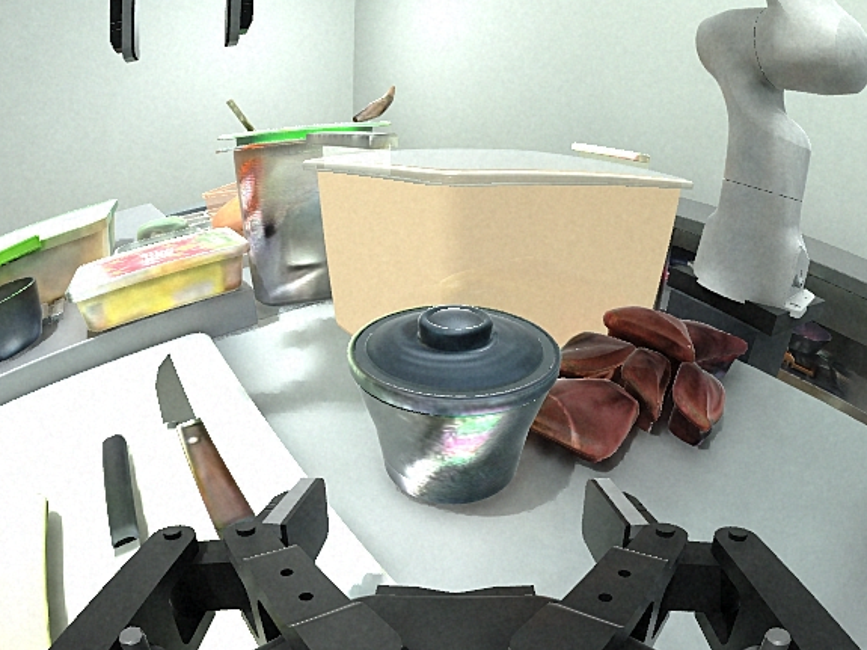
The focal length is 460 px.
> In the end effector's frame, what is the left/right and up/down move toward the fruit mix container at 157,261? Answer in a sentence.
Before approaching the fruit mix container at 157,261, the arm must first move 10.4 inches left and 4.6 inches up.
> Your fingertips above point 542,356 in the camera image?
No.
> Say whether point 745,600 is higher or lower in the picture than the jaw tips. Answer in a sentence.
Point 745,600 is lower in the picture.
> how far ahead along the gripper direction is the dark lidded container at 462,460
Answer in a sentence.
Along where the gripper points, the separation between its tips and the dark lidded container at 462,460 is 2.2 inches.
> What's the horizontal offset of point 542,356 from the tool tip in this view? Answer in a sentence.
Compared with the fingertips, point 542,356 sits off to the side by 1.6 inches right.
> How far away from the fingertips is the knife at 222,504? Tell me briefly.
Distance from the fingertips to the knife at 222,504: 4.6 inches.
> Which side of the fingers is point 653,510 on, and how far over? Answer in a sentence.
The side-to-side move that centers the gripper on point 653,510 is 4.2 inches right.
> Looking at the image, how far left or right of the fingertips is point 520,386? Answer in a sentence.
The lateral offset of point 520,386 from the gripper fingertips is 1.1 inches right.
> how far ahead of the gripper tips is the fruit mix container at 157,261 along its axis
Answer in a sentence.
Ignoring sideways offset, the fruit mix container at 157,261 is ahead of the fingertips along the gripper's axis by 8.2 inches.
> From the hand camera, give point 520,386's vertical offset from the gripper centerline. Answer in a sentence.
The vertical component of point 520,386's offset from the gripper axis, in the wrist image, is 1.2 inches up.
